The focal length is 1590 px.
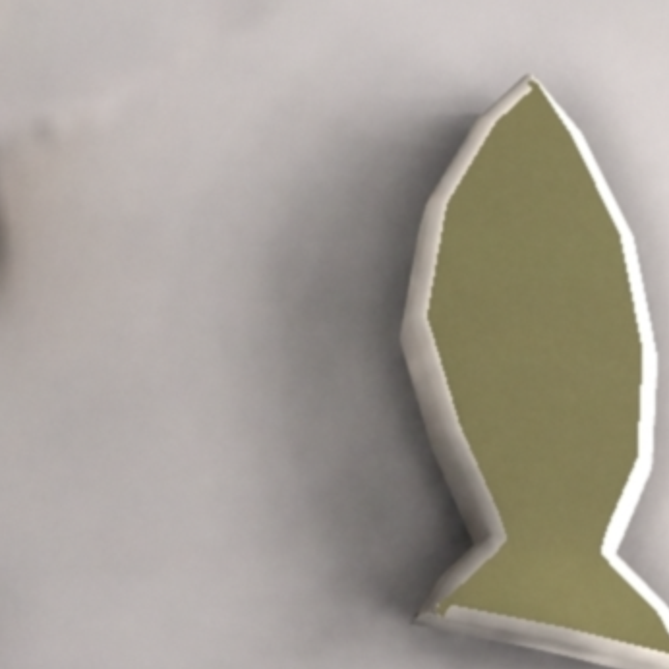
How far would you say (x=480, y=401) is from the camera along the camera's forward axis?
14.7cm

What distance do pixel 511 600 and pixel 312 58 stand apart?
2.43 inches

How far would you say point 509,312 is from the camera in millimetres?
149

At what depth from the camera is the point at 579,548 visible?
14.3cm

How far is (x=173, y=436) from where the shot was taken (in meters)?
0.160

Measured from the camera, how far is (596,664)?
0.152 m

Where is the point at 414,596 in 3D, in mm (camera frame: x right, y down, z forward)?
(8, 26, 155)

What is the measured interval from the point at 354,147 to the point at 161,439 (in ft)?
0.118

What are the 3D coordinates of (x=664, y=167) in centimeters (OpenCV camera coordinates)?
(3.4, -1.7, 16.3)

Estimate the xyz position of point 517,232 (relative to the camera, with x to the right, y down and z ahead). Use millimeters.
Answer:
(17, -10, 150)

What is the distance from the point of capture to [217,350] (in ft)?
0.530

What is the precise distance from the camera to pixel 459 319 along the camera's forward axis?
149 millimetres

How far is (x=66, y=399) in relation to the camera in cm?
16.1

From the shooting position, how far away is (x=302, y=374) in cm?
16.1
